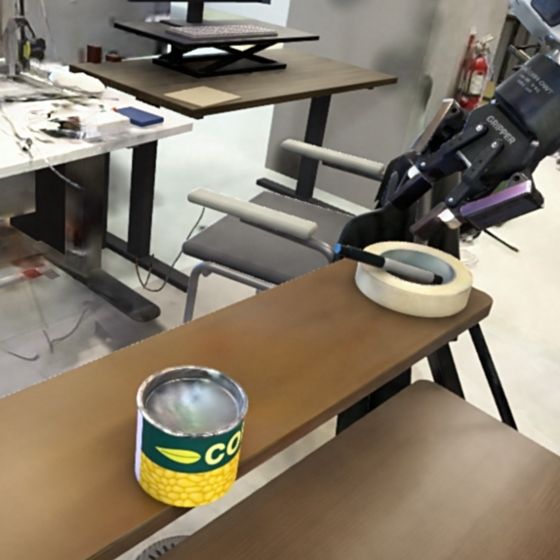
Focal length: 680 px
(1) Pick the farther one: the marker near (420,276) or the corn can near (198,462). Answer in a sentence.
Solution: The more distant is the marker.
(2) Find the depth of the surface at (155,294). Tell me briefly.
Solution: Roughly 88.0 inches from the viewpoint.
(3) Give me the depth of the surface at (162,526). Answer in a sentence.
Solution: It's 15.8 inches away.
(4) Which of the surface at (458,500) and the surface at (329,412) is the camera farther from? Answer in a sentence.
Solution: The surface at (458,500) is further.
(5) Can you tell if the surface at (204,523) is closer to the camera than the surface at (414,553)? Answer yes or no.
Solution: No
